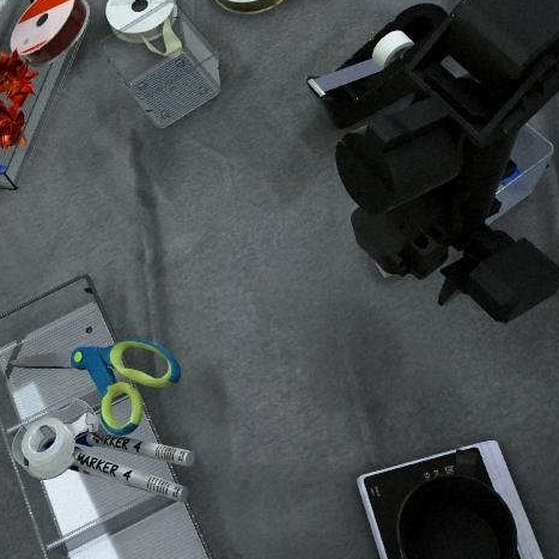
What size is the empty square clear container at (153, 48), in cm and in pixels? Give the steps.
Actual size ~ 11.6 cm
Edges: (139, 16), (196, 107)
Size in the image = sqrt((196 - 139)**2 + (107 - 16)**2) = 107 px
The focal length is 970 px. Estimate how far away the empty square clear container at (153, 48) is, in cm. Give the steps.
Distance from the camera = focal length * actual size / size in the image = 970 * 11.6 / 107 = 105.2 cm
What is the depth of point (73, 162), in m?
1.07
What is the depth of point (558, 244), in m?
0.90
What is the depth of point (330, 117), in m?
1.00
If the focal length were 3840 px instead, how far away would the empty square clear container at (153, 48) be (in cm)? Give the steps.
Distance from the camera = focal length * actual size / size in the image = 3840 * 11.6 / 107 = 416.3 cm
